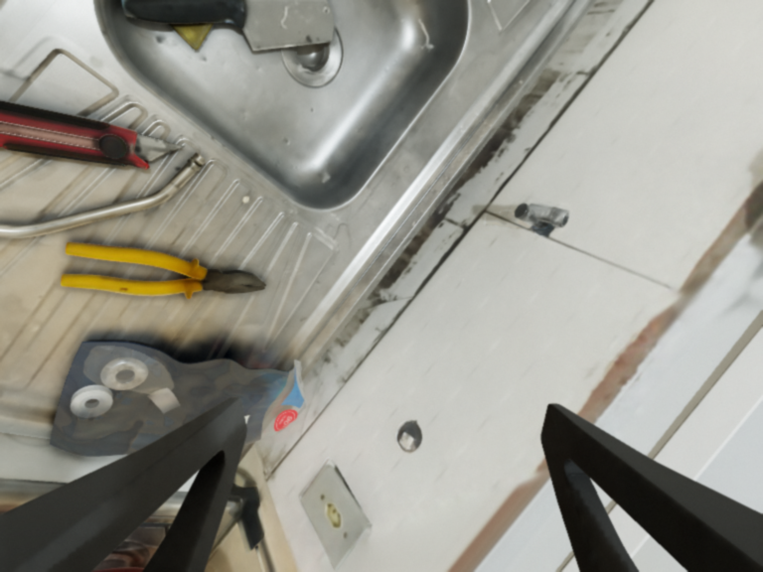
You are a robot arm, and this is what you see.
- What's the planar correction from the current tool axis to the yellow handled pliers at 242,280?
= 7.8 in left; 4.6 in down
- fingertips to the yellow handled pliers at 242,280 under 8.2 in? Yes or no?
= no
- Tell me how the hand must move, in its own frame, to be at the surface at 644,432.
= 9.5 in right; 7.6 in down; 7.5 in forward
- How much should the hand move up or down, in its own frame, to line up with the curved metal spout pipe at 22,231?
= 0.7 in down
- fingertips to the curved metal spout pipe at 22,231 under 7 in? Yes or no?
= no
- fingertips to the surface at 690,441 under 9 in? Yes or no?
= no
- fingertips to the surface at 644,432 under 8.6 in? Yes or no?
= no
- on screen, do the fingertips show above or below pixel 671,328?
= below
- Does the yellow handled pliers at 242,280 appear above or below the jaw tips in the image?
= above
